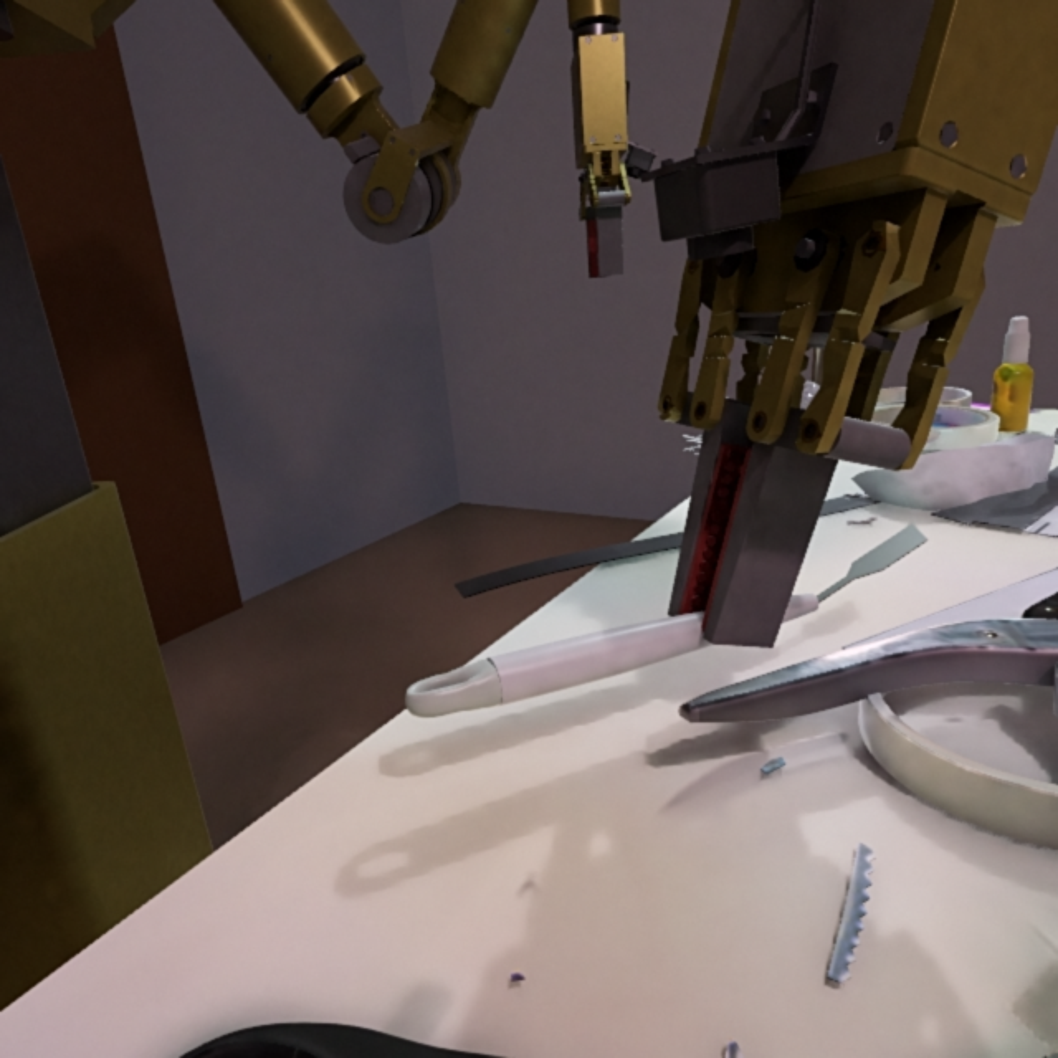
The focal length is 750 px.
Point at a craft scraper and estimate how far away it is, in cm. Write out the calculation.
Position in the image: (551, 663)
Edge pixels: (405, 703), (702, 631)
Size in the image = sqrt((702 - 405)^2 + (703 - 631)^2) = 306 px
Actual size ≈ 9.0 cm
Depth = focal length * actual size / size in the image = 750 * 9.0 / 306 = 22.1 cm
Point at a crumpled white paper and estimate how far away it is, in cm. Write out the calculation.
Position in the image: (956, 480)
Edge pixels: (953, 449), (965, 504)
Size in the image = sqrt((965 - 953)^2 + (504 - 449)^2) = 56 px
Actual size ≈ 2.8 cm
Depth = focal length * actual size / size in the image = 750 * 2.8 / 56 = 37.5 cm
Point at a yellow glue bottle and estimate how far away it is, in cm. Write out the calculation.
Position in the image: (1012, 392)
Edge pixels: (1007, 432), (1014, 363)
Size in the image = sqrt((1014 - 1007)^2 + (432 - 363)^2) = 69 px
Actual size ≈ 4.9 cm
Depth = focal length * actual size / size in the image = 750 * 4.9 / 69 = 53.3 cm
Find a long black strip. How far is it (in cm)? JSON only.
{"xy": [564, 561], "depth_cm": 37.0}
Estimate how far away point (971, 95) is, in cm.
16.4
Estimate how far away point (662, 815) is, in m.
0.193
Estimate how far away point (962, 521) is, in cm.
37.3
